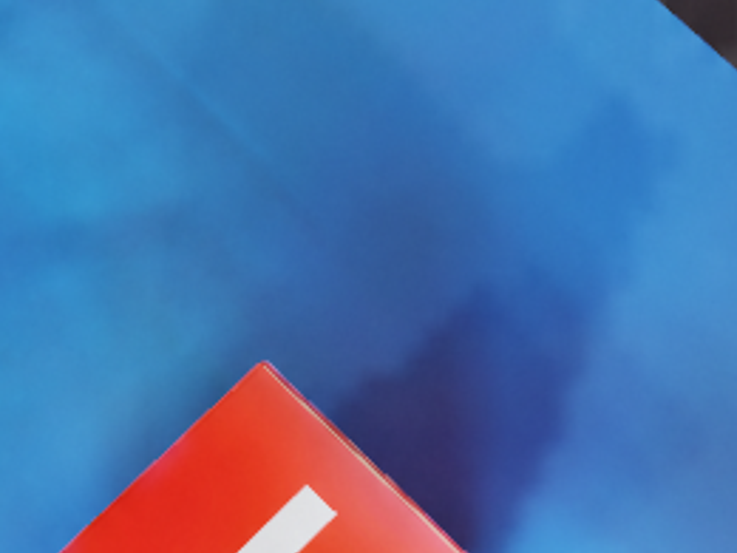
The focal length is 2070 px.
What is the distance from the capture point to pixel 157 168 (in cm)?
24.9

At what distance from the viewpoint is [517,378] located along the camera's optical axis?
0.778 feet

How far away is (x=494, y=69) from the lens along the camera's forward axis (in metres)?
0.250

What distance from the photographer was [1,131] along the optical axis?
0.825 ft

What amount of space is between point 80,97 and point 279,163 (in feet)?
0.084

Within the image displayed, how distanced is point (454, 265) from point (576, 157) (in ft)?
0.065

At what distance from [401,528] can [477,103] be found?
2.64 inches

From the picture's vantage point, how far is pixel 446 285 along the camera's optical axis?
241 mm

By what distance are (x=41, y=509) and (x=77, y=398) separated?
0.044ft

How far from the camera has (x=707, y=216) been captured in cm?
24.2

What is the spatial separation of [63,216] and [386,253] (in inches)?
1.53

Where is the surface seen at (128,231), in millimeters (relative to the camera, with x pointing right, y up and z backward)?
(-28, 5, -246)

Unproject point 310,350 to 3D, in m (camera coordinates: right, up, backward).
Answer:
(-0.007, -0.009, -0.240)

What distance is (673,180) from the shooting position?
244 mm

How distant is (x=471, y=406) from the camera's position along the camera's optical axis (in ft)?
0.775

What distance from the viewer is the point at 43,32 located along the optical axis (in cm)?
25.5

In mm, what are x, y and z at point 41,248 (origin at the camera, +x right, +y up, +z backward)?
(-39, 3, -246)
